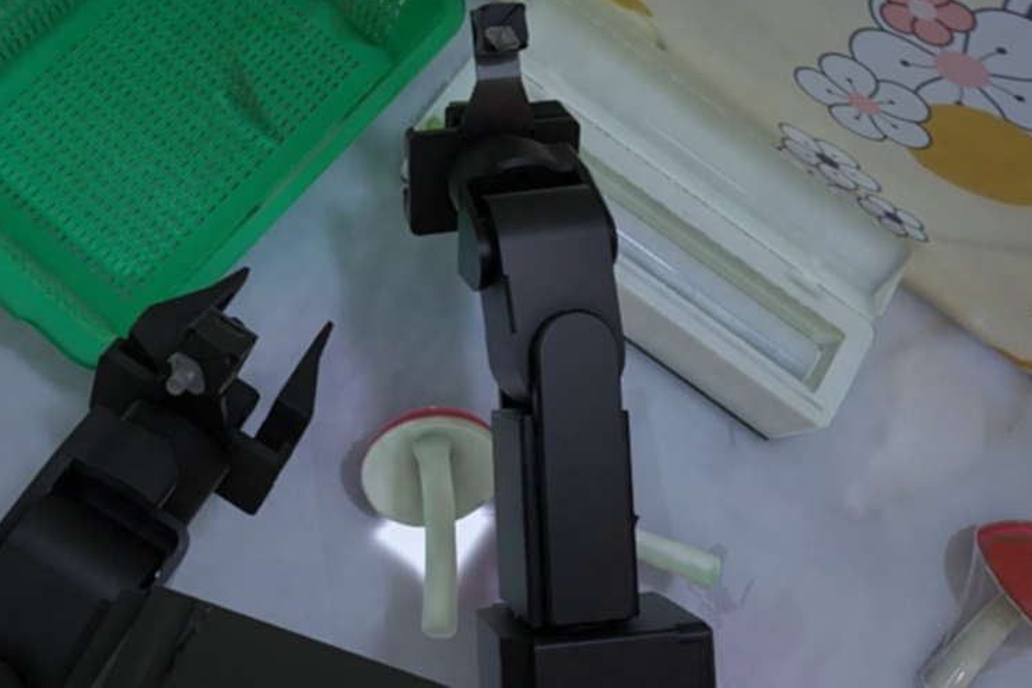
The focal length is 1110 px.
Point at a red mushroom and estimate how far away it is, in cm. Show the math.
Position in the image: (427, 464)
Edge pixels: (424, 407), (434, 637)
Span in the image = √((434 - 424)² + (637 - 407)²) = 230 px
Physical span ≈ 13.6 cm
Depth = focal length × physical span / span in the image = 1110 × 13.6 / 230 = 65.6 cm
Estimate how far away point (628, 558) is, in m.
0.54
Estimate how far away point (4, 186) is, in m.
0.76
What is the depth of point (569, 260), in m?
0.56
